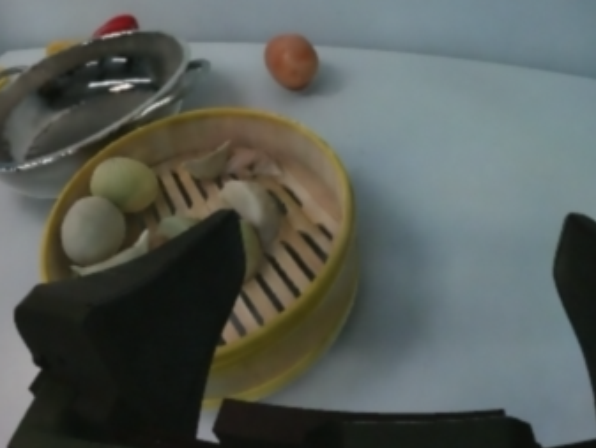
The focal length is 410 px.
Give the depth of the silver pot seen at <48, 98> relative to the camera. I need it in cm. Roughly 47.2 centimeters.
Looking at this photo, what's the depth of the potato seen at <296, 69> (cm)? Roughly 42.2 centimeters.
What is the distance between the camera and the beige round bun seen at <92, 247> (cm)? Roughly 25.2 centimeters.
Which of the pinkish dumpling seen at <252, 160> and the yellow green round food seen at <114, 174> is at the front, depth-wise? The yellow green round food.
